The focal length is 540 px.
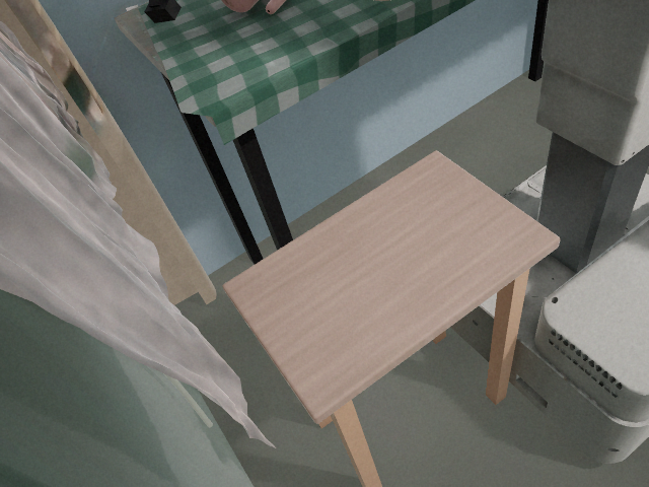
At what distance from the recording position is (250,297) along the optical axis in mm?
782

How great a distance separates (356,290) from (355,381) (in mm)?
136

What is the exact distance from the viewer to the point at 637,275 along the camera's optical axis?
82.2 centimetres

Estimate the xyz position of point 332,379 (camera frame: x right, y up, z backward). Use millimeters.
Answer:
(10, -172, -679)

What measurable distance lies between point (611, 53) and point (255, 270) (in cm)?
56.2

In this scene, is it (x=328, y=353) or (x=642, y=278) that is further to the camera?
(x=642, y=278)

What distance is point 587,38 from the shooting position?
0.70m

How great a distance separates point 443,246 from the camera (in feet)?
2.55

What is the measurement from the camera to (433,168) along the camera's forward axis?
878 mm

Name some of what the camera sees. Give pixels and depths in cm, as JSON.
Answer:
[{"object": "wooden stool", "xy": [392, 294], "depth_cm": 74.1}]

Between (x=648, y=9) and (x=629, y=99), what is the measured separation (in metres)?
0.12

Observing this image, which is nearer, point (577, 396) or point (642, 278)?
point (642, 278)

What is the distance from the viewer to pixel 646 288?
31.92 inches

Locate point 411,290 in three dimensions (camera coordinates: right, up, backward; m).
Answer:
(0.119, -0.065, -0.740)

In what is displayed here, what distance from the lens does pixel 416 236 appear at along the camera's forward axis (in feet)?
2.62

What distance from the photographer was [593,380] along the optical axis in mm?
860

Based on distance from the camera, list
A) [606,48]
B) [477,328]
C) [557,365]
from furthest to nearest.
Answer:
[477,328]
[557,365]
[606,48]

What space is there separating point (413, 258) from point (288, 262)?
7.30 inches
